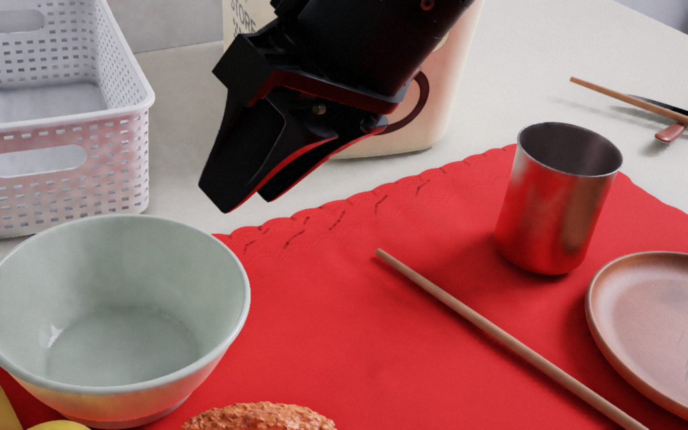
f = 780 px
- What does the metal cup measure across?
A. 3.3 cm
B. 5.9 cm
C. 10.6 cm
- B.
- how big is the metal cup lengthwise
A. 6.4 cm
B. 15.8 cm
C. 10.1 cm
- C.
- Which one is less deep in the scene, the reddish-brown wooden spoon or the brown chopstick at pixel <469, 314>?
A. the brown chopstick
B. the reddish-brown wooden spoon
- A.
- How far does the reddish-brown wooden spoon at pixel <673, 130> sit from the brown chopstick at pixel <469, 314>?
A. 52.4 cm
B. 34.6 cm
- B.
